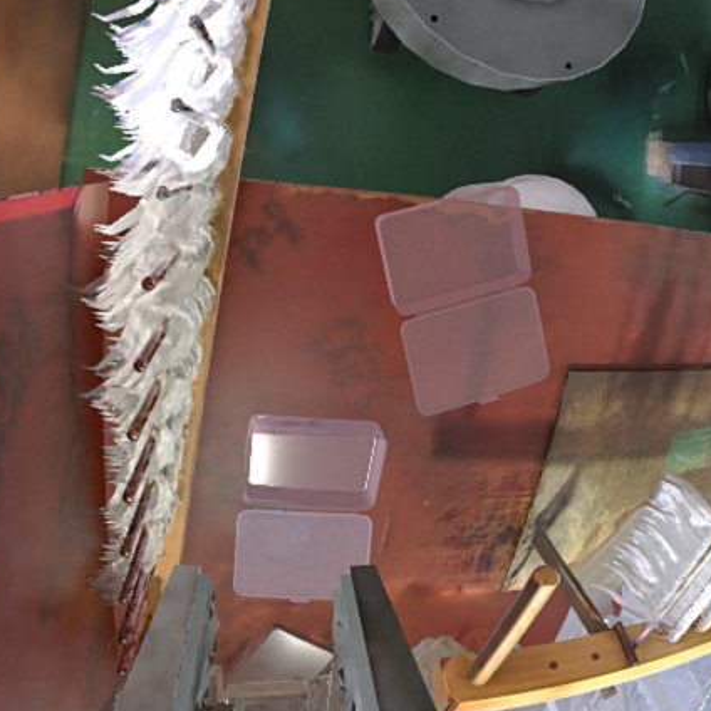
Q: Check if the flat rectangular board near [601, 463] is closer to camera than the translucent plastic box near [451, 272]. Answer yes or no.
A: no
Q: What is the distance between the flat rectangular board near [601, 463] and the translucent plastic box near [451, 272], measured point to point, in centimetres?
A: ~20.2 cm
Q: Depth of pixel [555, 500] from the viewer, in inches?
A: ~16.2 in
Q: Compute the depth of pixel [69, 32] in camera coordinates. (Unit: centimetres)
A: ~87.8 cm
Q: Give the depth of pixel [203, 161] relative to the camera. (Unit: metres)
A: ~0.213 m
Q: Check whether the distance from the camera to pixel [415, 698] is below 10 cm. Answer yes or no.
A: yes
